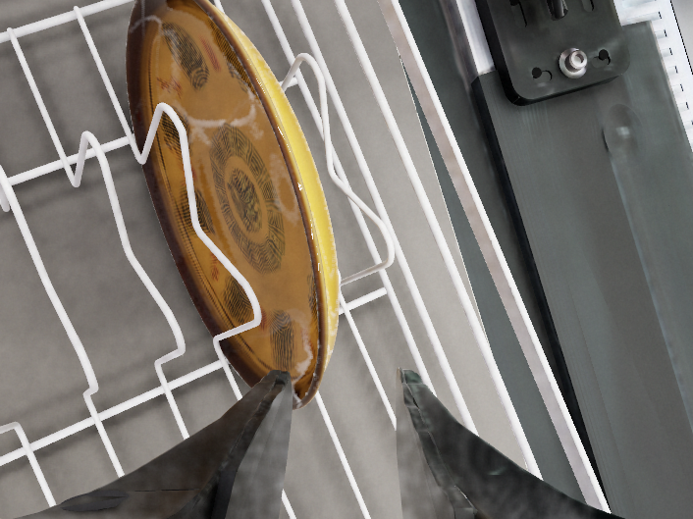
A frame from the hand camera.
Input: Give me the depth of pixel 23,400. Answer in inches. Answer in JSON.
Output: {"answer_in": 9.6}
Input: How distant is pixel 347,342 from pixel 645,230? Answer in inches. Answer in JSON.
Output: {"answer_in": 7.0}
Input: the depth at pixel 602,324? Answer in inches. Answer in JSON.
Output: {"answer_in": 11.4}
Input: Find the depth of pixel 460,42. Answer in inches. Answer in JSON.
Output: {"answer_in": 11.8}
Input: Pixel 107,276 and pixel 645,230: which of them is farther from the lens? Answer in JSON.
Output: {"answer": "pixel 645,230"}
Input: How far into the scene is pixel 347,342, counting from the camera? Answer in inches. Answer in JSON.
Output: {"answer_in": 10.5}
Input: I'd like the distance from the camera to pixel 521,285. Answer in inches. Answer in JSON.
Output: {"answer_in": 11.7}
Input: How far apart, point to point, are pixel 107,276 and pixel 521,285? Answer in inches. Answer in JSON.
Output: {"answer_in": 8.6}
